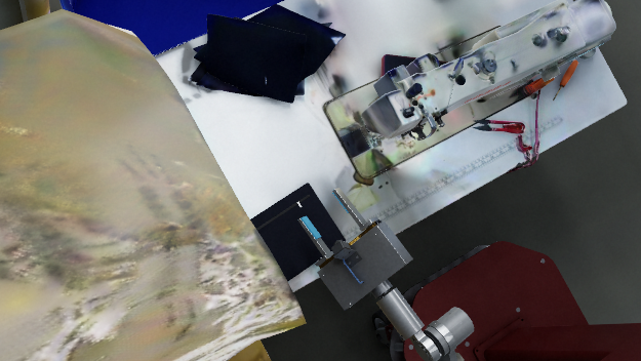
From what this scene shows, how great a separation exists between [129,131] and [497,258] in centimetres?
126.8

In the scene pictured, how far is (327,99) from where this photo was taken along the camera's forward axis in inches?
63.08

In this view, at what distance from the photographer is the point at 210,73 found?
1.514m

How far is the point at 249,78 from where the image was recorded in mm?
1531

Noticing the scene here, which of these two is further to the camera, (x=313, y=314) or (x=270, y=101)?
(x=313, y=314)

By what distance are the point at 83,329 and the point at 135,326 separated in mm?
69

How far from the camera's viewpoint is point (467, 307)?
2051mm

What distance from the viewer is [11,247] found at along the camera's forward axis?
3.400ft

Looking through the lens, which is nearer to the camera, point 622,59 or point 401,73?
point 401,73

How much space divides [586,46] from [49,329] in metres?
1.129

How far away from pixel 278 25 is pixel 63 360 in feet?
2.633

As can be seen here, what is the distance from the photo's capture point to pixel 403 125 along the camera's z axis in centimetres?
140.7

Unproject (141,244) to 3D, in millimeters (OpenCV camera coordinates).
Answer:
(-245, 87, 1084)

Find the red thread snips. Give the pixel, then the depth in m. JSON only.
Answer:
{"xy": [510, 124], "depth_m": 1.713}

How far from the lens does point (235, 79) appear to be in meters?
1.525

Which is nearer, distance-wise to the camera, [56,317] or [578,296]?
[56,317]

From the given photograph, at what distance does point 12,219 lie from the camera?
41.07 inches

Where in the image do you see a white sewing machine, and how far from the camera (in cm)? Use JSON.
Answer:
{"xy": [479, 76], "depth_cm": 146.2}

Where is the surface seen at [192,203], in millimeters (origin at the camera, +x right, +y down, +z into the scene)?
(-181, 33, 1120)
